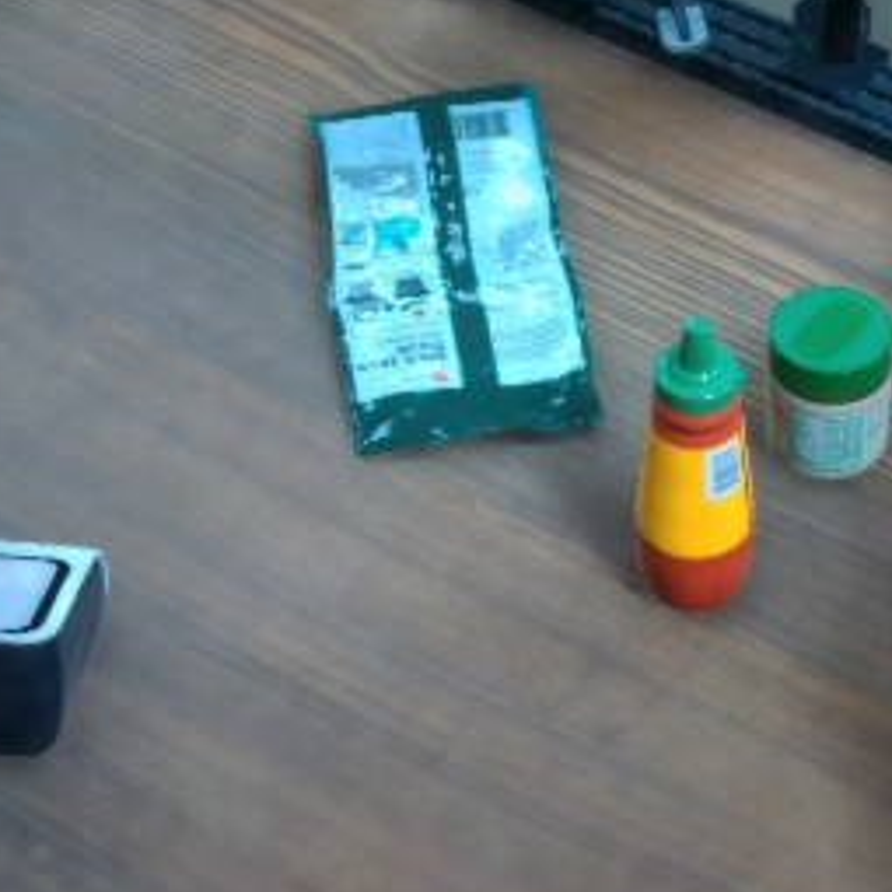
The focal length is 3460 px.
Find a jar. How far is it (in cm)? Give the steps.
Pixel: (844, 432)
Opposite edges: (766, 417), (887, 428)
Size in the image = √((887 - 766)² + (428 - 417)²) = 121 px
Physical size ≈ 6.5 cm
Distance from the camera = focal length · physical size / size in the image = 3460 · 6.5 / 121 = 185.9 cm
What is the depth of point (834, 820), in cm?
169.5
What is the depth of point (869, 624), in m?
1.789
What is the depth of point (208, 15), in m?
2.147
